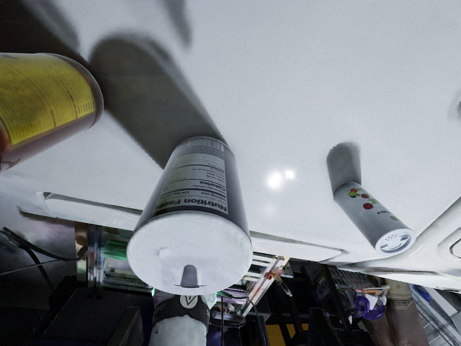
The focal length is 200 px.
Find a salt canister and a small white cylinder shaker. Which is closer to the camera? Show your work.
Salt canister: at (183, 248), depth ~ 13.0 cm
Small white cylinder shaker: at (392, 243), depth ~ 21.3 cm
Depths: 13.0 < 21.3
Answer: salt canister
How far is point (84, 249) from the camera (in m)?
0.50
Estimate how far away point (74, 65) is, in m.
0.17
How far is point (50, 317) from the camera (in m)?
0.57
